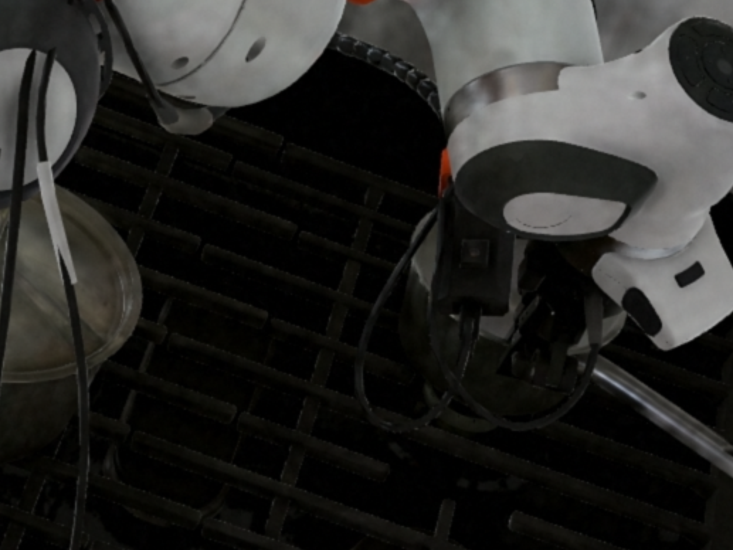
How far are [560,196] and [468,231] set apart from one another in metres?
0.127

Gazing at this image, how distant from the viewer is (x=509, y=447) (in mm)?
1982

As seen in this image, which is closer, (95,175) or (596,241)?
(596,241)

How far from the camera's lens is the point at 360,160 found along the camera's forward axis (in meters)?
2.108

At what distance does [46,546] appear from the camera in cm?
177.4

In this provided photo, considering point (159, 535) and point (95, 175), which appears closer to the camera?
point (159, 535)

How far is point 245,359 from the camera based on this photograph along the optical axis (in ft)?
6.139

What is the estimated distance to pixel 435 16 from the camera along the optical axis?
1.619 metres

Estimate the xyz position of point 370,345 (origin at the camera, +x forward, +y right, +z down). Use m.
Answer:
(2.025, 0.003, 0.050)

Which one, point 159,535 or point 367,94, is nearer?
point 159,535

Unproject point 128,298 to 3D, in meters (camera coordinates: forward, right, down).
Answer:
(1.732, -0.145, 0.014)

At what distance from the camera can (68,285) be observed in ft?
4.116

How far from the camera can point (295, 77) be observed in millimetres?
1448

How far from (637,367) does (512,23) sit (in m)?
0.476

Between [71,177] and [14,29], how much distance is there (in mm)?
790

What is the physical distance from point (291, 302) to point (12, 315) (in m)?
0.382

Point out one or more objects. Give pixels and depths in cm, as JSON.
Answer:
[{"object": "stove grate", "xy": [288, 282], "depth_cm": 194.5}]

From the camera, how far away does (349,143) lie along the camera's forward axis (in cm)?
210.1
